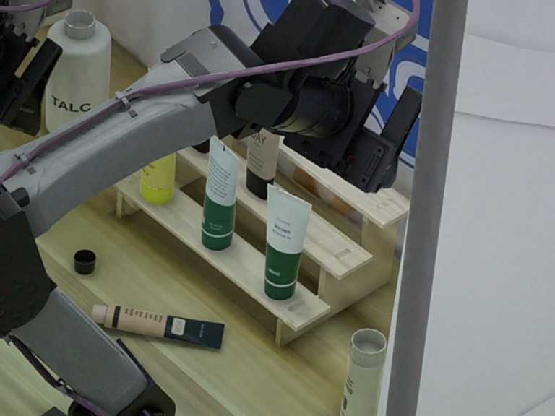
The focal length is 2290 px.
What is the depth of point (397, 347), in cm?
145.7
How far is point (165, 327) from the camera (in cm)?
231.7
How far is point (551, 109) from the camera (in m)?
1.540
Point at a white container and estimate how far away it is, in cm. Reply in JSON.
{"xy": [364, 368], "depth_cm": 219.4}
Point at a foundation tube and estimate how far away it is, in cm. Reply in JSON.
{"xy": [152, 326], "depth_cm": 231.5}
